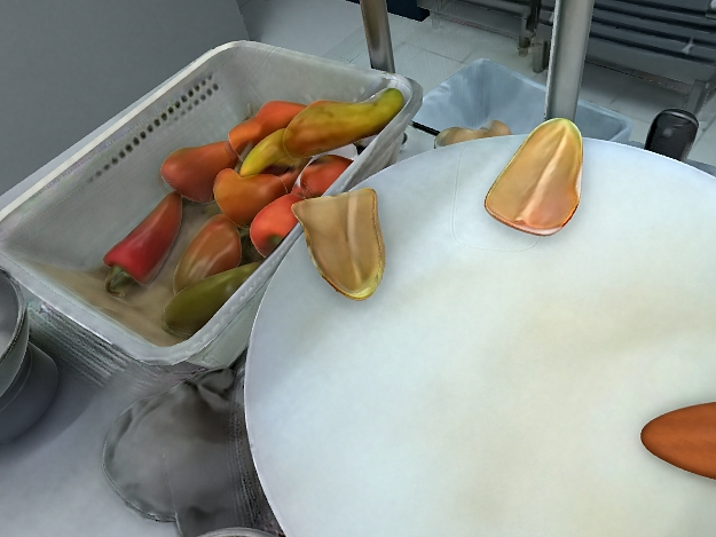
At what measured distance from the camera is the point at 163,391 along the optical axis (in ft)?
1.576

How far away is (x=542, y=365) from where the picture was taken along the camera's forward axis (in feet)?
1.049

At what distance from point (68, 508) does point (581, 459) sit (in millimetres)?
390

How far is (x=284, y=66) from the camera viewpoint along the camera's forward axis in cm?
59.0

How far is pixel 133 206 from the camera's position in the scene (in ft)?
1.960

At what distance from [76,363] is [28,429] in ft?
0.224

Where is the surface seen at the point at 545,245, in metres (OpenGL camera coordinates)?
(0.129, 0.016, -0.370)

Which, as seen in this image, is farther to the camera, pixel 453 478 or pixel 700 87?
pixel 700 87

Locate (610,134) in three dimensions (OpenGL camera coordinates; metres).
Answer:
(0.430, 0.229, -0.922)

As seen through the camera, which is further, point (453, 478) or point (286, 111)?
point (286, 111)

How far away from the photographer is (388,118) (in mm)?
492

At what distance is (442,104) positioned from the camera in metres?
1.051

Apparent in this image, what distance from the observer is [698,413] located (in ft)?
0.916

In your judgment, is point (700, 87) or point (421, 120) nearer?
point (421, 120)

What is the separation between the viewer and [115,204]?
0.580m

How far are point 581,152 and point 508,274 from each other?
0.114m

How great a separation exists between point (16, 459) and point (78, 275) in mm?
176

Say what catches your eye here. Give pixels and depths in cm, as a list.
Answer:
- long red pepper (144, 250): 54.3 cm
- long yellow pepper (361, 120): 49.8 cm
- tan pepper slice (360, 262): 37.8 cm
